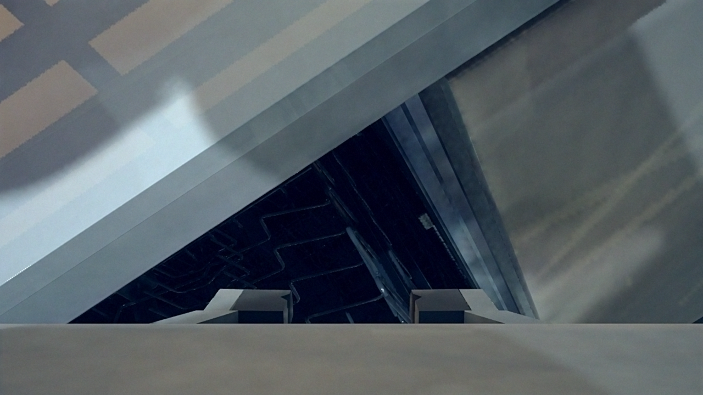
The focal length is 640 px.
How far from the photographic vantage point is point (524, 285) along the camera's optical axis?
52.4 centimetres

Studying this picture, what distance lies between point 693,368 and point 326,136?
0.679 feet

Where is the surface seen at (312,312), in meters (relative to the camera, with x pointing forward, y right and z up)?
(0.933, -0.057, -0.169)

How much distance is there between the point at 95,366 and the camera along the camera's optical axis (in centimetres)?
6.6

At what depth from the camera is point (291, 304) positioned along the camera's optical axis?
5.11 inches

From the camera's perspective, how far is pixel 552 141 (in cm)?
37.3

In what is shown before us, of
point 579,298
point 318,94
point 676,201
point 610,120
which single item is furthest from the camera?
point 579,298

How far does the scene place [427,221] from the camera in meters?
0.52

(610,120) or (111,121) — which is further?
(610,120)

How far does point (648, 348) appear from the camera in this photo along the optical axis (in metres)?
0.07

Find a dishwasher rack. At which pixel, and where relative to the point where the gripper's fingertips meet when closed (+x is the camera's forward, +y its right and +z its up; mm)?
(345,206), offset (294, -4, 20)

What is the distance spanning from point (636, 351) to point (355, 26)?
0.19m

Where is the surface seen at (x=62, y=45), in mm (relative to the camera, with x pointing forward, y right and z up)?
(311, -141, 75)

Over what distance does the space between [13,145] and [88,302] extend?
0.08 meters

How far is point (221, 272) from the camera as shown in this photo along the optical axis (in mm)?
1074

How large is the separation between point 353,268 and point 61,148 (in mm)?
735

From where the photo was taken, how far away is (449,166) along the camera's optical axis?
1.387 ft

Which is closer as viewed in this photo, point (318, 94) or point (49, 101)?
point (318, 94)
